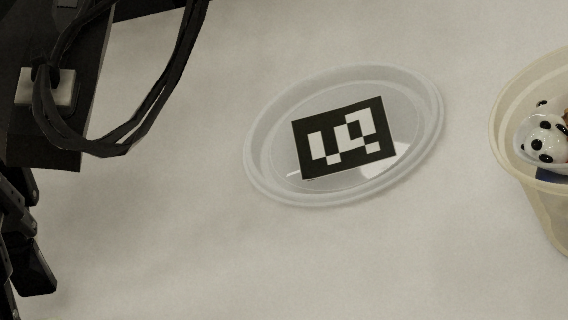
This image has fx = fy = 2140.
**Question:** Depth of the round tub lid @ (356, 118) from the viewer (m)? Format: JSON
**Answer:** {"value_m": 1.2}

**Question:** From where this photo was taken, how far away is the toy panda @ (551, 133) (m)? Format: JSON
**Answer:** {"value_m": 1.1}

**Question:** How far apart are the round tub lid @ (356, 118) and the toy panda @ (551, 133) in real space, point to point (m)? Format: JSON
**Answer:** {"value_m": 0.2}

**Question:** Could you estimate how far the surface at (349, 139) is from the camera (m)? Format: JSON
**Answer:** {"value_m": 1.2}

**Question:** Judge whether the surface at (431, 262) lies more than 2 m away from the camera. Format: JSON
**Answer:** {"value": false}

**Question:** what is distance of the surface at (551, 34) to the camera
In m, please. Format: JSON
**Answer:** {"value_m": 1.3}

